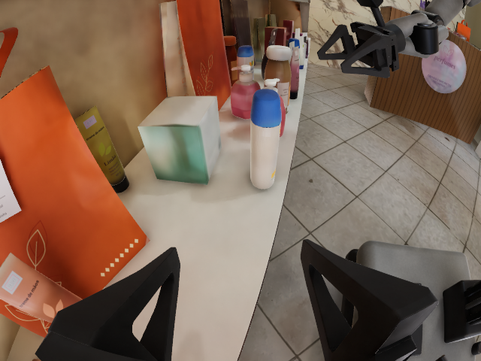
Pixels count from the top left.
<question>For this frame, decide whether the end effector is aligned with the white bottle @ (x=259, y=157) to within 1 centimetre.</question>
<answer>nope</answer>
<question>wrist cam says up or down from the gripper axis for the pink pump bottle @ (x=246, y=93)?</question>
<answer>up</answer>
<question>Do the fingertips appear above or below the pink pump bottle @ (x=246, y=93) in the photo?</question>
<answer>below</answer>
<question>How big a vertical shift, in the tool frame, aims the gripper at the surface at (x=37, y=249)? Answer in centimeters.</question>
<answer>3.1 centimetres down</answer>
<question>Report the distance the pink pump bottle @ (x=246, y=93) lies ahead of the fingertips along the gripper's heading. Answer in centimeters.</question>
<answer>35.5 centimetres</answer>
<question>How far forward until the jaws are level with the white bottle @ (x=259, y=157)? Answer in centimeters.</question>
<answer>16.9 centimetres</answer>
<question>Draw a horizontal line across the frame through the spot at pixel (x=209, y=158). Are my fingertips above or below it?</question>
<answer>below</answer>
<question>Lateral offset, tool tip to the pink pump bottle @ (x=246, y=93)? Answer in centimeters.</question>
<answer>2.9 centimetres to the right</answer>
